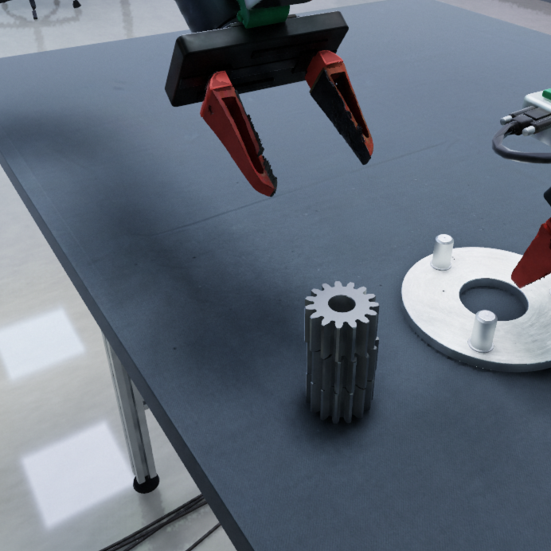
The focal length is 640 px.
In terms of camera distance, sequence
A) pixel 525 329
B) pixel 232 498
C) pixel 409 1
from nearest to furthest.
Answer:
pixel 232 498 < pixel 525 329 < pixel 409 1

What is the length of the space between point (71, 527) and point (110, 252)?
0.997 m

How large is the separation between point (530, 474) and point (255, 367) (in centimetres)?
18.1

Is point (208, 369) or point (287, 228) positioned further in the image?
point (287, 228)

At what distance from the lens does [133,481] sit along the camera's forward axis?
142.2 centimetres

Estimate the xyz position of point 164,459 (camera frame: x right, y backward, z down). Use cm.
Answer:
(-24.5, -147.0, 40.8)

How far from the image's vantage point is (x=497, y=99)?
0.810 metres

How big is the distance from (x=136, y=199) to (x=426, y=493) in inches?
15.26

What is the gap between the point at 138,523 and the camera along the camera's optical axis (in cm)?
134.8

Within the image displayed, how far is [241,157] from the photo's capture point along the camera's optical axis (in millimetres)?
354

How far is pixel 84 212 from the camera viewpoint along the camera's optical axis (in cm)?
59.5

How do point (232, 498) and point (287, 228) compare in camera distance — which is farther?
point (287, 228)

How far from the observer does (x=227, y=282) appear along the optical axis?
0.507 meters

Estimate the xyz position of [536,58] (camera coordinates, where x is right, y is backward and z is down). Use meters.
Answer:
(0.402, -0.947, -0.335)

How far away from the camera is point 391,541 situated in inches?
12.99

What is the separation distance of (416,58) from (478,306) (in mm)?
593

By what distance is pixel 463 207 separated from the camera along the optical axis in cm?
59.3
